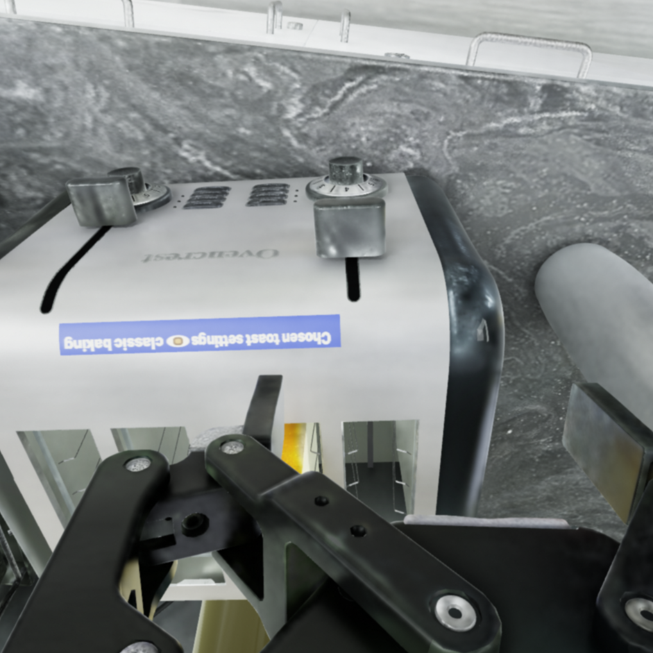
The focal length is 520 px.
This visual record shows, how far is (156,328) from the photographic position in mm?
232

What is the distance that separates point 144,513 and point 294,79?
31.4 cm

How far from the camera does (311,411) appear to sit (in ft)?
0.813

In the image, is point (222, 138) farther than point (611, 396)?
Yes

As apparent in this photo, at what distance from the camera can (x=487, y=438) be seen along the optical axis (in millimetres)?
270

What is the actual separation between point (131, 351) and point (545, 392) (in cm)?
38.6

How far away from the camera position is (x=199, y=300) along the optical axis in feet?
0.768

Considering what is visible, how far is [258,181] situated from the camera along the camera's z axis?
0.360 metres

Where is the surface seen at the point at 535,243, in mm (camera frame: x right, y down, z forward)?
(162, -65, 402)

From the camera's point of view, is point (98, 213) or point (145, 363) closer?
point (145, 363)

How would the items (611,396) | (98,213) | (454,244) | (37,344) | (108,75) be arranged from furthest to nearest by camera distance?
(108,75) → (98,213) → (454,244) → (37,344) → (611,396)

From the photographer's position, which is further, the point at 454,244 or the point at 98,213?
the point at 98,213

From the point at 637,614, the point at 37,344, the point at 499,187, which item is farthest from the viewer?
the point at 499,187

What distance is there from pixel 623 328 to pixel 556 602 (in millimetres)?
270

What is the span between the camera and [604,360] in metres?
0.308

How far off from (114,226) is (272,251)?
0.353 feet

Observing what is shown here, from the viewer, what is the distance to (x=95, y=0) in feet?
2.533

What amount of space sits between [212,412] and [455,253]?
141 mm

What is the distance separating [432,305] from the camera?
9.00 inches

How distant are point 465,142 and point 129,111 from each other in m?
0.234

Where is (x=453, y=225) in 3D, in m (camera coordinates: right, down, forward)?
(0.071, -0.057, 0.289)

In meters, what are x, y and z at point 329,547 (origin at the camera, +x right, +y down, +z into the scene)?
(0.000, 0.033, 0.080)

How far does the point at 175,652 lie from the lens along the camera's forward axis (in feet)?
0.222
